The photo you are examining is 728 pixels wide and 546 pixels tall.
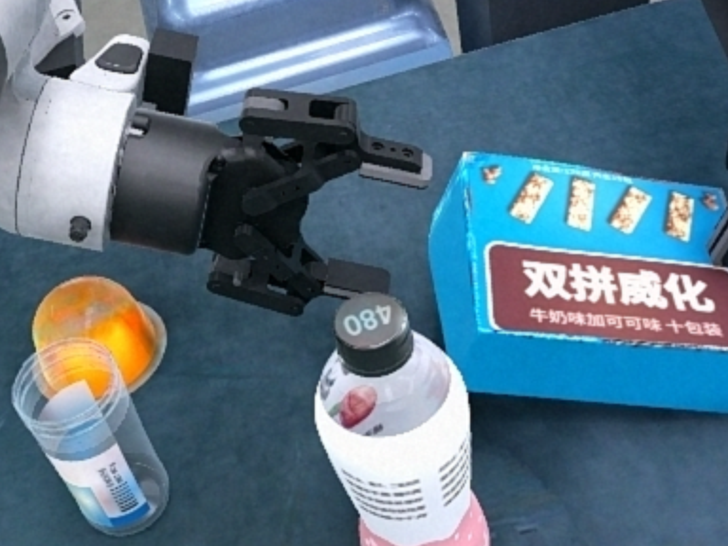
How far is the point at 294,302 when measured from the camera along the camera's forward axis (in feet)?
2.252

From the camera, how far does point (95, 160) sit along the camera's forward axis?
1.943 feet

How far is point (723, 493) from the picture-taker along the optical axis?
24.80 inches

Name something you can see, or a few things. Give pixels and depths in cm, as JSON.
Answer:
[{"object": "clear jar", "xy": [116, 446], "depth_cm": 61.0}]

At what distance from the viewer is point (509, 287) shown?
2.040ft

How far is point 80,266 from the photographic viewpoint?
822 mm

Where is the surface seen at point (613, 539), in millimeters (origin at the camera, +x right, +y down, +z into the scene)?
(129, 138, 622)

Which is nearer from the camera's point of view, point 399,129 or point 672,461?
point 672,461

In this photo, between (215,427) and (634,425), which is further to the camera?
(215,427)

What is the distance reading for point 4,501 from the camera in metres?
0.696

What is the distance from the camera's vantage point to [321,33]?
40.30 inches

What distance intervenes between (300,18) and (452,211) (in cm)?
39.3

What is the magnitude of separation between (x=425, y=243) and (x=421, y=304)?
0.175 feet

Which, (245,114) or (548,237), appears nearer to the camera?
(245,114)

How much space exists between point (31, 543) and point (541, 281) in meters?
0.326

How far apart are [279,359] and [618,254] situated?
0.722 ft

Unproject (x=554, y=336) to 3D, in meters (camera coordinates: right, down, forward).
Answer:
(0.097, 0.032, 0.605)

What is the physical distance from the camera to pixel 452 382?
495 mm
